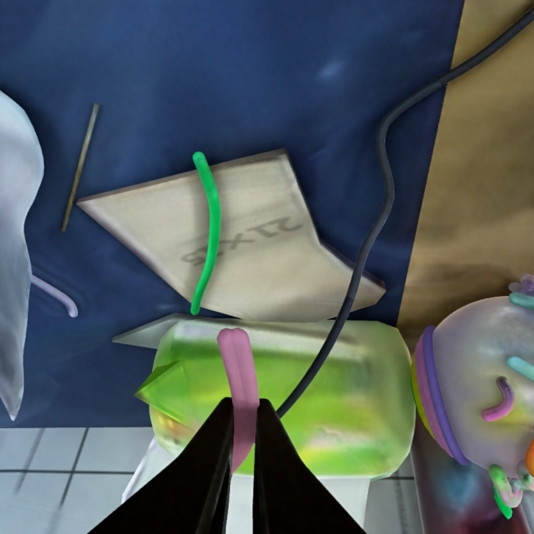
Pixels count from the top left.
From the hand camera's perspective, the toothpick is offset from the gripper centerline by 4.2 cm up.
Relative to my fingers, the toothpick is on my left.
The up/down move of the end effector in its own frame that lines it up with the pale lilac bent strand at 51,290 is 4.1 cm down.
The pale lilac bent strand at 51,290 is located 21.2 cm from the end effector's fingertips.
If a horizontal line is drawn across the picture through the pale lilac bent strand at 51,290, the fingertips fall below it.
